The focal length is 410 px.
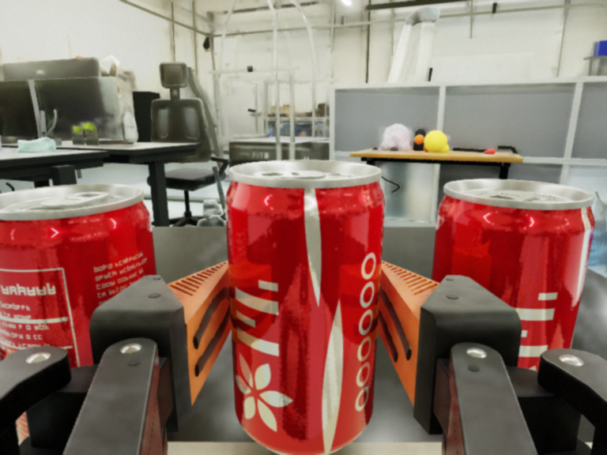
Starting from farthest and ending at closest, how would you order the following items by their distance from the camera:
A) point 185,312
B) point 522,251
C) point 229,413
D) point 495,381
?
1. point 229,413
2. point 522,251
3. point 185,312
4. point 495,381

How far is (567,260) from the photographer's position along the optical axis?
140mm

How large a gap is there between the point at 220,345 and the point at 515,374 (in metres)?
0.095

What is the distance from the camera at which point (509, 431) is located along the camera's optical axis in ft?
0.229

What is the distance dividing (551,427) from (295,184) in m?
0.084

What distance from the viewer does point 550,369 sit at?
0.086 meters

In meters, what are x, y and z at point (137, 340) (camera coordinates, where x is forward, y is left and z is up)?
(0.098, 0.040, -0.027)

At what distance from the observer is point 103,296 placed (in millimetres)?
136

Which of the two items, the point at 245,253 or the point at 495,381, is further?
the point at 245,253

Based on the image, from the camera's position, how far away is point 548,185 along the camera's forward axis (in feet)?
0.570

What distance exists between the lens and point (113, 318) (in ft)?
0.333

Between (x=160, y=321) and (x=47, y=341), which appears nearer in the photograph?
(x=160, y=321)

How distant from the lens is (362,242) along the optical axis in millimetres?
127

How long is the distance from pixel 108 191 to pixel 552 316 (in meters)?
0.178

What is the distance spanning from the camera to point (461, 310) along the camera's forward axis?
0.344 ft

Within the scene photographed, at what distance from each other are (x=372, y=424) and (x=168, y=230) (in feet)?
1.201

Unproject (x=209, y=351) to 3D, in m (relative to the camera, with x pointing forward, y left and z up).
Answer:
(0.128, 0.029, -0.039)

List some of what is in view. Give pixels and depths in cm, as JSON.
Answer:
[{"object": "red soda can", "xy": [334, 228], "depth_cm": 12.0}]
